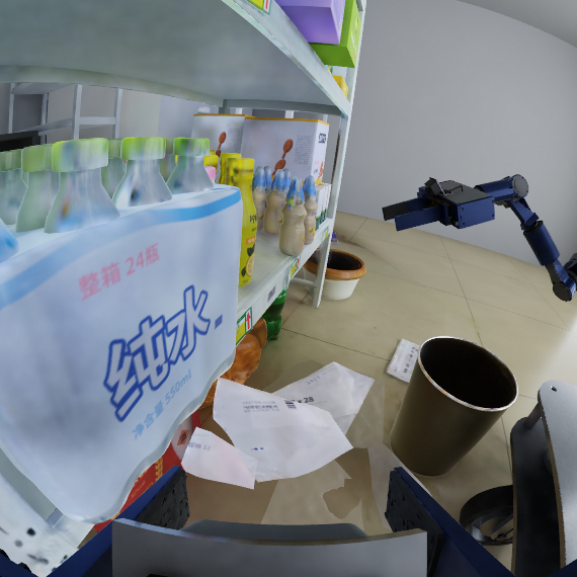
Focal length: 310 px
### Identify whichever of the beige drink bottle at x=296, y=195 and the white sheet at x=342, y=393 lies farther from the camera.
the white sheet

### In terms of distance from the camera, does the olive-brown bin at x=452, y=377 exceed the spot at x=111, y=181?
yes

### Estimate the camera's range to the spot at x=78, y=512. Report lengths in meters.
0.128m

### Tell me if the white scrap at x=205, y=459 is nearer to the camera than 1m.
yes

